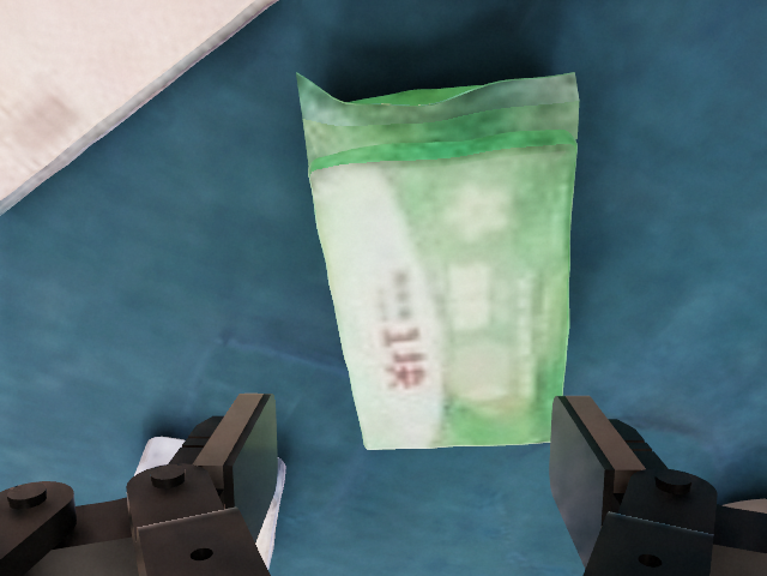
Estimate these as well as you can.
How wide does the hand have to open to take the green rectangular pack @ (451, 227), in cm? Round it. Write numbers in words. seven centimetres
